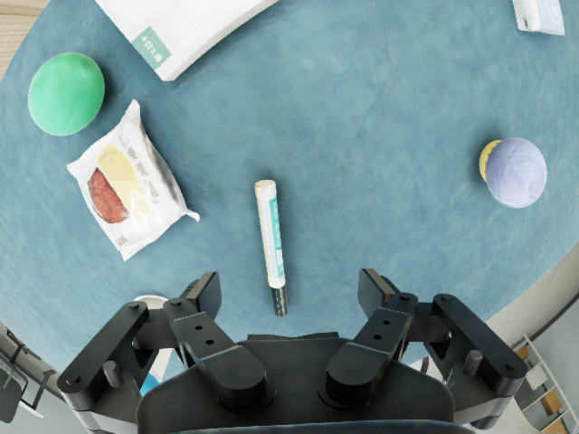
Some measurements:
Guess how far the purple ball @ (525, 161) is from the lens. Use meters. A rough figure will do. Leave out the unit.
0.14

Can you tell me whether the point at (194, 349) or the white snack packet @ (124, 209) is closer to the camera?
point at (194, 349)

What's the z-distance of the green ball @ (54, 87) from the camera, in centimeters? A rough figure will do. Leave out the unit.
10

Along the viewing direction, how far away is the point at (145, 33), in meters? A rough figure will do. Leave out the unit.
0.12

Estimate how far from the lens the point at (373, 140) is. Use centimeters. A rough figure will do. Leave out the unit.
19

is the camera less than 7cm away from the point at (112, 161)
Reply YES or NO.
NO

